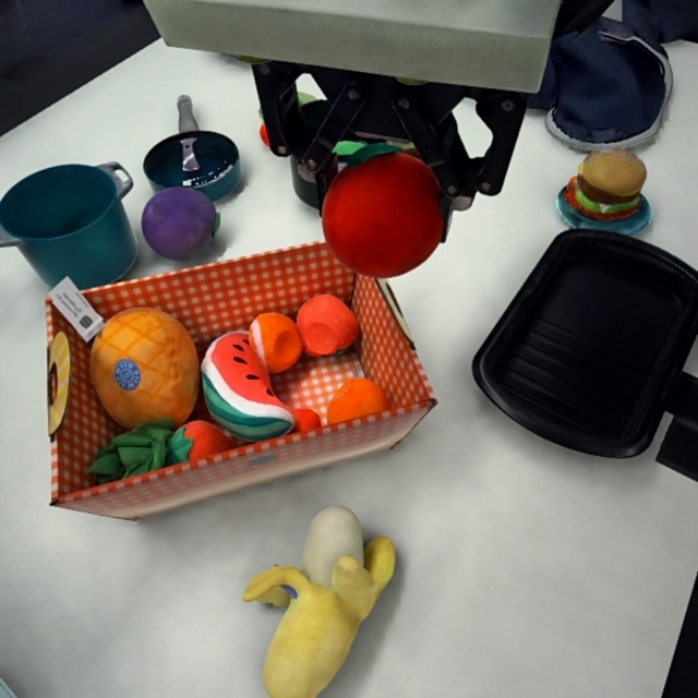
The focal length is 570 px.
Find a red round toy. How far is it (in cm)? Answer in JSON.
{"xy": [372, 201], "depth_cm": 31.7}
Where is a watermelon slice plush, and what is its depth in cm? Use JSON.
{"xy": [233, 369], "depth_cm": 45.4}
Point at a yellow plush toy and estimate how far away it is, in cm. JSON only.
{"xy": [329, 582], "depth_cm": 36.9}
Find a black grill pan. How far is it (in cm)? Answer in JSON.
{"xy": [569, 372], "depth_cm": 51.8}
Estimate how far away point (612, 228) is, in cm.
62.3
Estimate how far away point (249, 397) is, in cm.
43.0
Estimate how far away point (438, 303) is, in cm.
57.1
